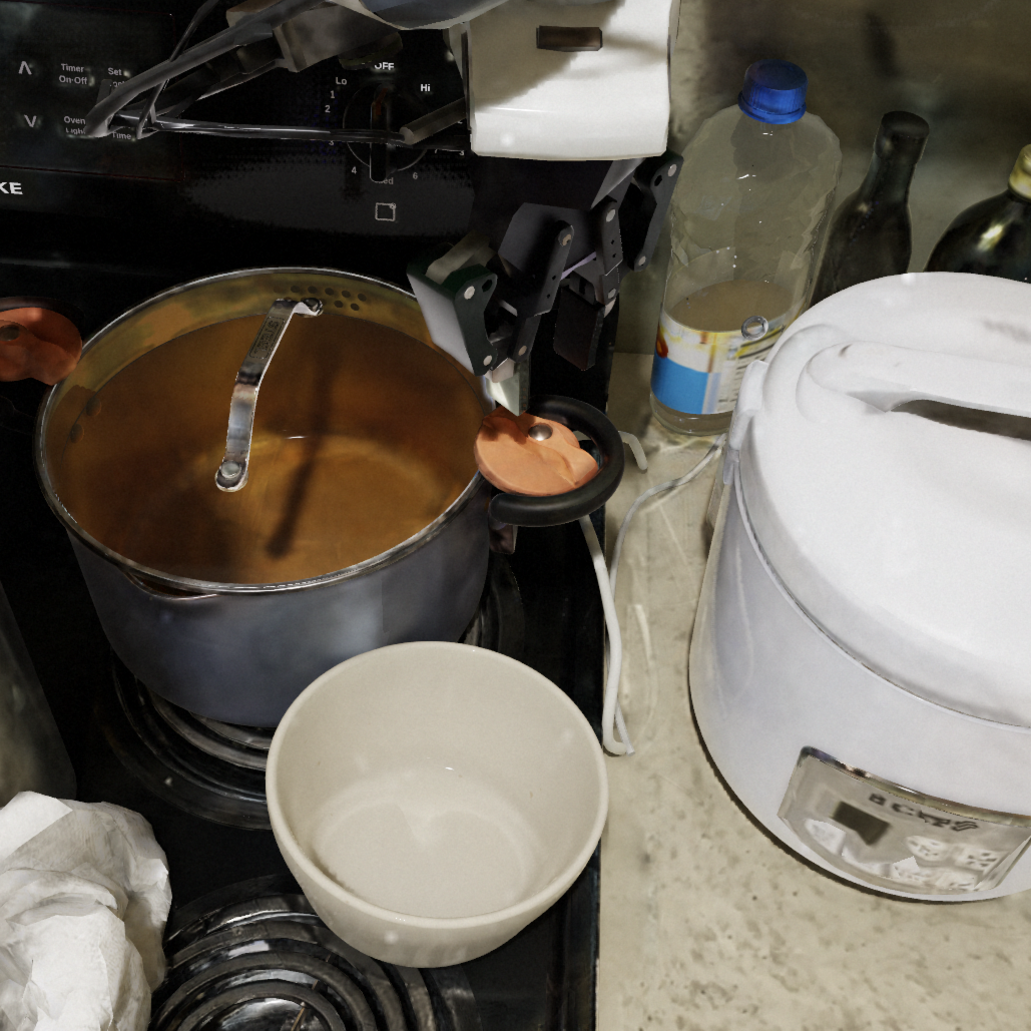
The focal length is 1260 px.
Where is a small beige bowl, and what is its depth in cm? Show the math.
Position in the image: (468, 765)
Endpoints: (295, 879), (579, 709)
Size in pixels = sqrt((579 - 295)^2 + (879 - 709)^2) = 331 px
Real size: about 15.6 cm
Depth = focal length * real size / size in pixels = 1260 * 15.6 / 331 = 59.4 cm
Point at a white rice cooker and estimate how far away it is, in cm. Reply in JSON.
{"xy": [909, 695], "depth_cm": 53.7}
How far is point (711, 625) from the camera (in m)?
0.663
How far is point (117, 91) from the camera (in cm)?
36.6
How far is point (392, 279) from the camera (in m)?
0.798
